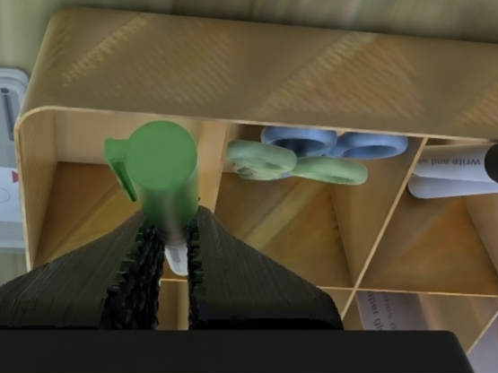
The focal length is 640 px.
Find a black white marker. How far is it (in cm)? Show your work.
Pixel: (461, 160)
Edge pixels: (453, 145), (453, 179)
Span in the image = 179 − 145 = 34 px
Real span ≈ 1.6 cm
Depth = focal length × real span / span in the image = 640 × 1.6 / 34 = 30.1 cm
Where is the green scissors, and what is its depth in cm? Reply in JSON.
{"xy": [281, 158], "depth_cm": 25.7}
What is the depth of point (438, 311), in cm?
41.3
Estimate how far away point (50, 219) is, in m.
0.34
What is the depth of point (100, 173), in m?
0.37
